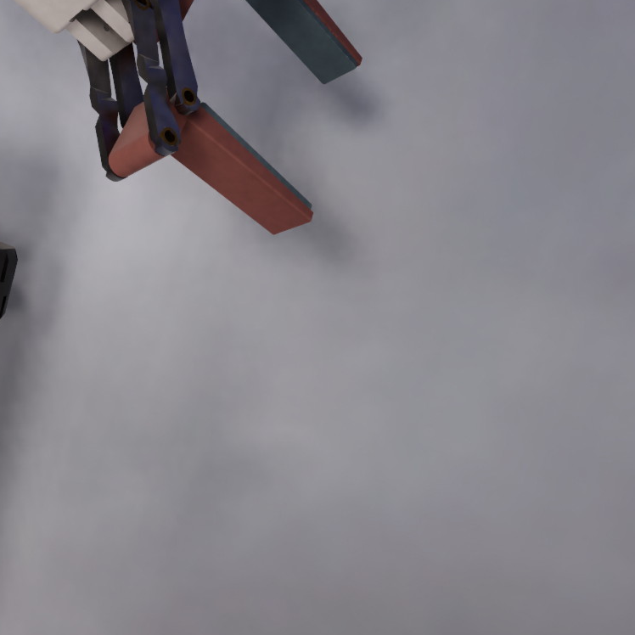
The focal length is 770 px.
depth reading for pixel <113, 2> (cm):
23.3
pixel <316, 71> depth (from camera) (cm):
33.8
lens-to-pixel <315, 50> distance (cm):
32.8
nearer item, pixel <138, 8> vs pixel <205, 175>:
pixel <138, 8>
